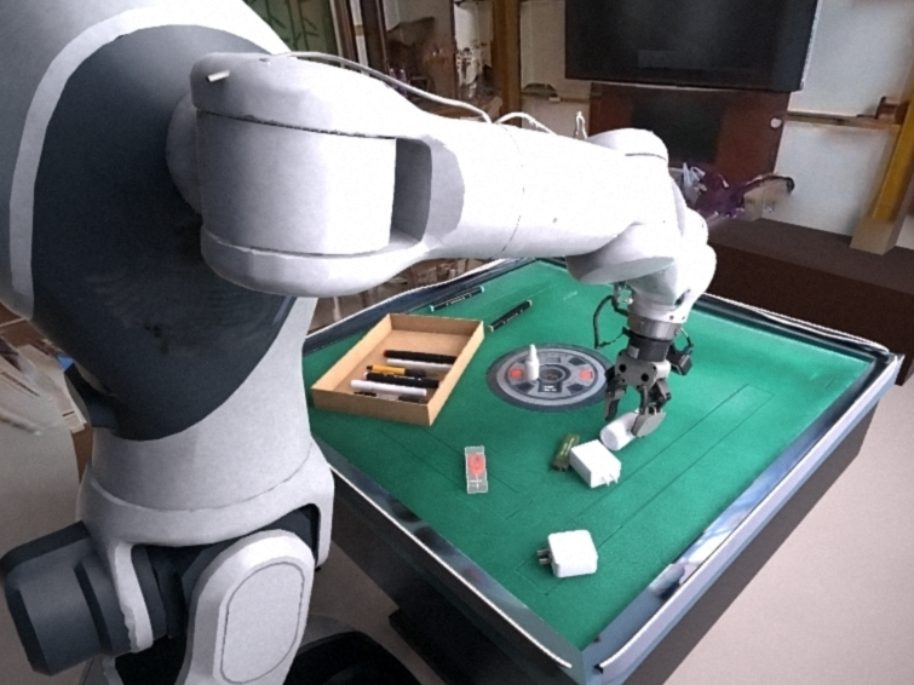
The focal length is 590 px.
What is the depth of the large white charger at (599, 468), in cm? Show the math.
Real size ~ 6.8 cm
Endpoints: (578, 445), (611, 481)
Size in pixels = sqrt((611 - 578)**2 + (481 - 445)**2) = 49 px
Depth = focal length * real size / size in pixels = 590 * 6.8 / 49 = 81.9 cm
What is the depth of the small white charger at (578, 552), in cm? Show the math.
Real size ~ 5.5 cm
Endpoints: (549, 556), (595, 550)
Size in pixels = sqrt((595 - 549)**2 + (556 - 550)**2) = 46 px
Depth = focal length * real size / size in pixels = 590 * 5.5 / 46 = 70.5 cm
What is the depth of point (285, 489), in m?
0.628
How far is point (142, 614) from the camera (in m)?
0.599
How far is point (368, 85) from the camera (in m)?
0.313
